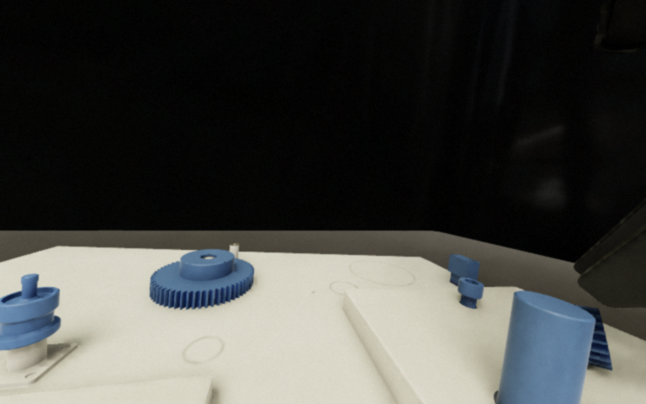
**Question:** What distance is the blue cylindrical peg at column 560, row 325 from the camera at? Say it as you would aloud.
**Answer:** five centimetres

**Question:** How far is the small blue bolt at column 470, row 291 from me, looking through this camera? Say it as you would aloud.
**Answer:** twelve centimetres

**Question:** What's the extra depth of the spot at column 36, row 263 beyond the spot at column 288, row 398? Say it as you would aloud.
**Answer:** eight centimetres

